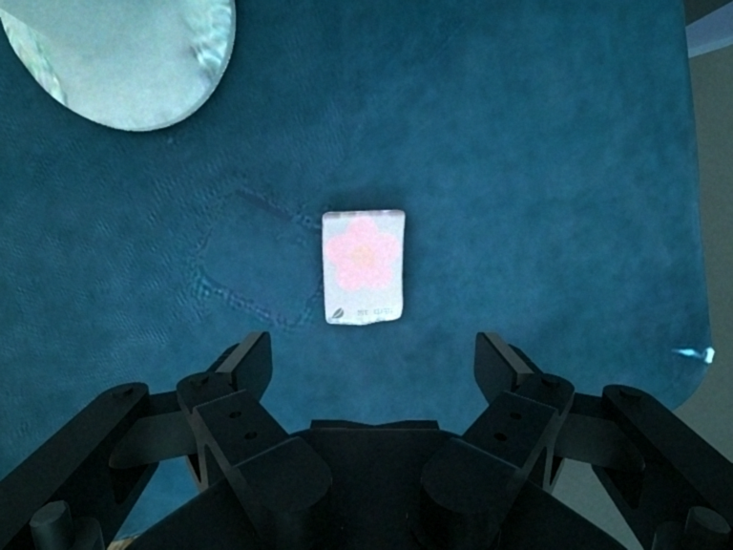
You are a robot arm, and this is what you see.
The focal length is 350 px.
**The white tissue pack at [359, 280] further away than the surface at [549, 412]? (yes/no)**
Yes

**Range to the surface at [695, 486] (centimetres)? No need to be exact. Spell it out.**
Six centimetres

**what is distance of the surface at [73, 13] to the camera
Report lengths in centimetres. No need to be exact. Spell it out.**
Seventeen centimetres

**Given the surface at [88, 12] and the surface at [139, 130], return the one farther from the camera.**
The surface at [139, 130]

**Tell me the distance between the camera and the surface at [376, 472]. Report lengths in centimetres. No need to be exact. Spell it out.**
Seven centimetres

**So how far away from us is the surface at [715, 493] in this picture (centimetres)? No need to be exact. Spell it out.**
Six centimetres

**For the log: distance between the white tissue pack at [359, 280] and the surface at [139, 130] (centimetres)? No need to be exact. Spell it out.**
Eighteen centimetres

